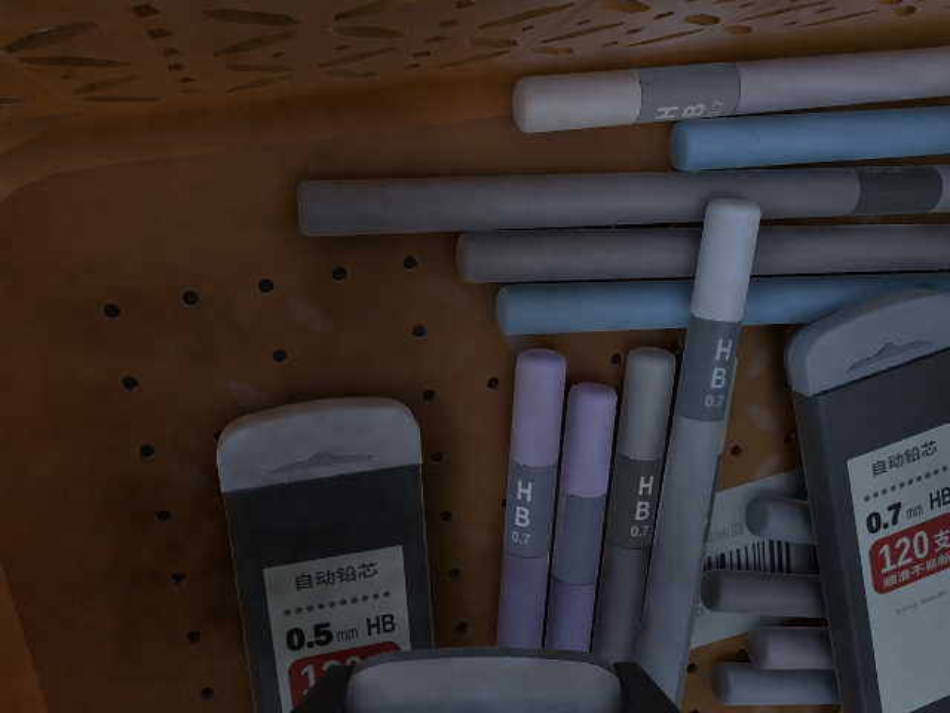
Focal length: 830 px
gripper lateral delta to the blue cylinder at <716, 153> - 1.6 in right
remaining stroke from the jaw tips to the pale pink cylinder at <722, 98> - 2.5 in
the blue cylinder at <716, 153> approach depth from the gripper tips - 2.5 in
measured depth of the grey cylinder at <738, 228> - 5.3 in
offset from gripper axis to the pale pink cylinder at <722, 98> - 1.6 in right, 2.6 in up
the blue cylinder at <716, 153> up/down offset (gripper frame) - 2.3 in up
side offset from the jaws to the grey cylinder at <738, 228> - 1.6 in right
